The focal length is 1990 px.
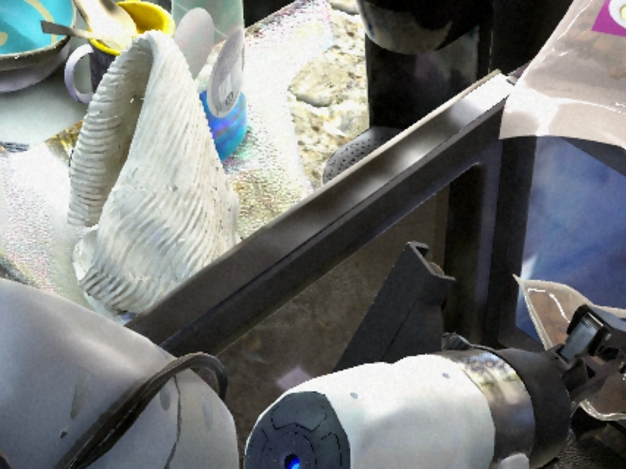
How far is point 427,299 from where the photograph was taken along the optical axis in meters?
1.187

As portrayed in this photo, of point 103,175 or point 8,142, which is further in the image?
point 8,142

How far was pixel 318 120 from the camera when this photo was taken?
1794 millimetres

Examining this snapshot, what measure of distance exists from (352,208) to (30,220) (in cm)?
49.0

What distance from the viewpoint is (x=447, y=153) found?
1.330m

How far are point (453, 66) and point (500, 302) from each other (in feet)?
0.802

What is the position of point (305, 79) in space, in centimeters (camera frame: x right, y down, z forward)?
(-0.7, -14.2, 183.7)

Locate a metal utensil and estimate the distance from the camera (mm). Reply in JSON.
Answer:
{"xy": [123, 41], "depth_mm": 1971}

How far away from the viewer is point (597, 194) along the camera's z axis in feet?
5.007

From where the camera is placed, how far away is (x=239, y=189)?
5.659 feet

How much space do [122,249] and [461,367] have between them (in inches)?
19.49

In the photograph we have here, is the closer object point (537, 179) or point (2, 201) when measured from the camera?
point (537, 179)

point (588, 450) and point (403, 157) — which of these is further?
point (588, 450)

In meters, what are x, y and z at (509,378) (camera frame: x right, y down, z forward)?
(0.112, 0.083, 1.142)

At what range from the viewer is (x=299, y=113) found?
180.1cm

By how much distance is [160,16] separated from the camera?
2003 millimetres

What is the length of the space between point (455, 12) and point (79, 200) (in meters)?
0.353

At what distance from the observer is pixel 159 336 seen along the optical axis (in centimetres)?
119.1
